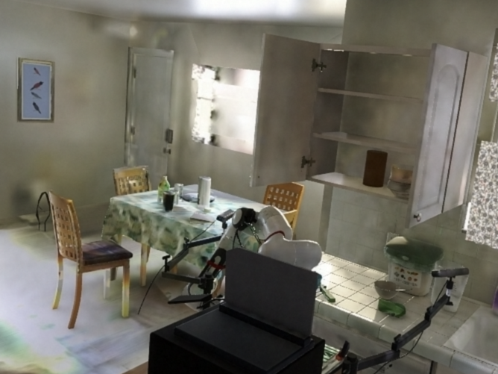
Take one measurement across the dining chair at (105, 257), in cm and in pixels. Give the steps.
Real span ≈ 58.8 cm
Edges: (57, 259), (132, 257)
Apparent span = √((132 - 57)² + (259 - 257)²) = 75 px
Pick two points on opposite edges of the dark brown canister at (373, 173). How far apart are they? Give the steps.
Real span ≈ 19.1 cm
Edges: (372, 187), (377, 150)
Apparent span = √((377 - 372)² + (187 - 150)²) = 37 px
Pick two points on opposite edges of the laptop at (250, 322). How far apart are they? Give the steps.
Real span ≈ 34.2 cm
Edges: (231, 363), (281, 260)
Apparent span = √((281 - 231)² + (363 - 260)²) = 114 px
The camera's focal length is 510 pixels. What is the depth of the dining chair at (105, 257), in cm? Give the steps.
Depth = focal length · real span / apparent span = 510 · 58.8 / 75 = 399.8 cm
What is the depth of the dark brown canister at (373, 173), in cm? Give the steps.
Depth = focal length · real span / apparent span = 510 · 19.1 / 37 = 263.3 cm
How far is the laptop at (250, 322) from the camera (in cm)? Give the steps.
Depth = focal length · real span / apparent span = 510 · 34.2 / 114 = 153.0 cm
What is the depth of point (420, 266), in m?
2.53
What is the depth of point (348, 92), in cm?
258.8
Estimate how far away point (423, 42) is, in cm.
262.2
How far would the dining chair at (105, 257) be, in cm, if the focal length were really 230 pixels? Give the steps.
Depth = focal length · real span / apparent span = 230 · 58.8 / 75 = 180.3 cm
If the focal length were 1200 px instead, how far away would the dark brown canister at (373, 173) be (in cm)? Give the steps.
Depth = focal length · real span / apparent span = 1200 · 19.1 / 37 = 619.5 cm
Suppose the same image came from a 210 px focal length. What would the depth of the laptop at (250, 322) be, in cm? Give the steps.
Depth = focal length · real span / apparent span = 210 · 34.2 / 114 = 63.0 cm
